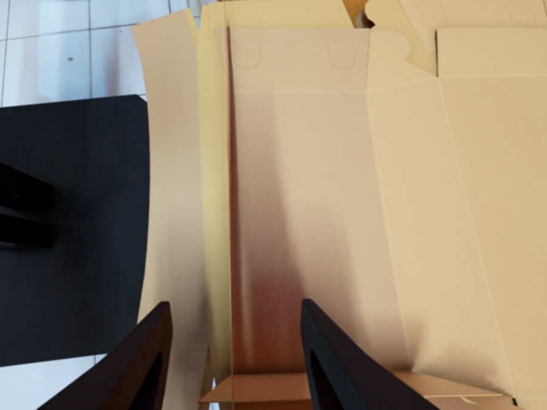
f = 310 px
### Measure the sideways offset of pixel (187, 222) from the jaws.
Left: 2.9 cm.

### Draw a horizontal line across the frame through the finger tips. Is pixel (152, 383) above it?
No.

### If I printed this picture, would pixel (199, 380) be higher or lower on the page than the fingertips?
Lower.

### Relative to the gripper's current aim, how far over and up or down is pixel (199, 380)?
Left: 1.9 cm and down: 7.4 cm.

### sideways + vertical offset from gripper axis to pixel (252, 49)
Right: 1.1 cm and up: 8.5 cm.

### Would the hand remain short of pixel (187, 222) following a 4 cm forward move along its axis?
Yes.

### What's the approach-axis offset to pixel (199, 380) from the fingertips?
2.8 cm.

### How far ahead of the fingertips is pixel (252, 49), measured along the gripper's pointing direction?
15.1 cm.

